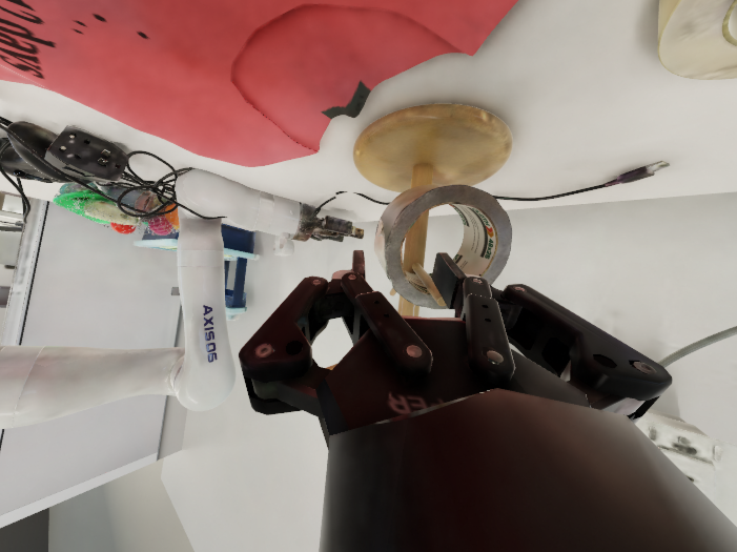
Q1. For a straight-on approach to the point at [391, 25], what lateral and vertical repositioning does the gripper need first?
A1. About 1.1 centimeters left and 13.7 centimeters up.

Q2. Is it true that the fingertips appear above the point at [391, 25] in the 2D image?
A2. No.

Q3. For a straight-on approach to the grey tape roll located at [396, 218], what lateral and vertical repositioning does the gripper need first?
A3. About 0.1 centimeters right and 2.7 centimeters up.

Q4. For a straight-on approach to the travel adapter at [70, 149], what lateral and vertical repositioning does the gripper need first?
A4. About 38.2 centimeters left and 7.1 centimeters up.

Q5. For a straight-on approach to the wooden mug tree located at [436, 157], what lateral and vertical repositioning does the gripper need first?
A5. About 5.3 centimeters right and 6.5 centimeters up.

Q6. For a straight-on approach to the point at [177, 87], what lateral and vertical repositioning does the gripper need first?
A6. About 17.0 centimeters left and 11.5 centimeters up.

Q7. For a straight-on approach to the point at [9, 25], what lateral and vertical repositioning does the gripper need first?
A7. About 21.8 centimeters left and 13.3 centimeters up.

